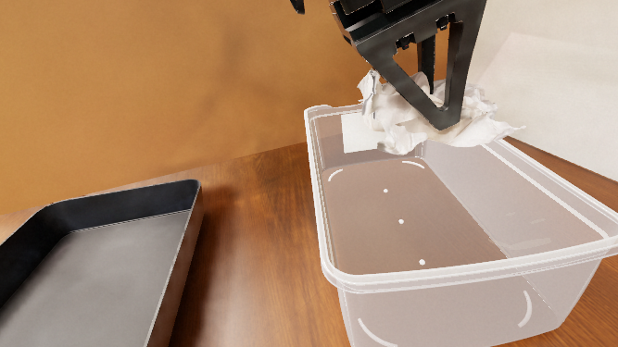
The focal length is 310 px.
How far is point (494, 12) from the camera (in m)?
0.507
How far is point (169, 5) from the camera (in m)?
0.433
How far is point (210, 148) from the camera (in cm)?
52.4
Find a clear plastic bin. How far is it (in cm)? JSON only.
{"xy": [472, 273], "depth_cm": 16.3}
